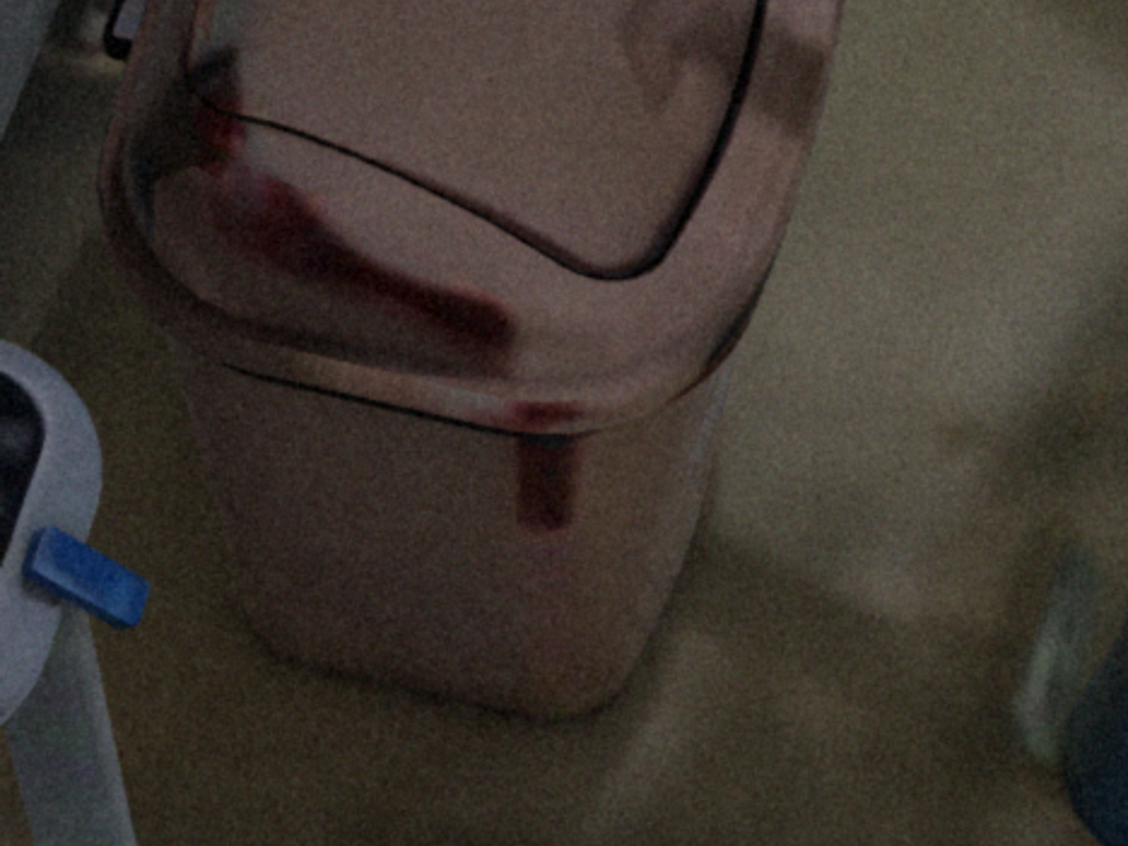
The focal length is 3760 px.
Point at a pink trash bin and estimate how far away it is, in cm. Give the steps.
Location: (389, 201)
Opposite edges: (123, 71), (770, 272)
Span in pixels = sqrt((770 - 123)^2 + (272 - 71)^2) = 678 px
True span: about 40.0 cm
Distance from the camera = focal length * true span / span in pixels = 3760 * 40.0 / 678 = 221.8 cm
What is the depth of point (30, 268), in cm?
282.6
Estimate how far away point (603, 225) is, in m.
2.197
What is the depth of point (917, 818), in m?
2.649
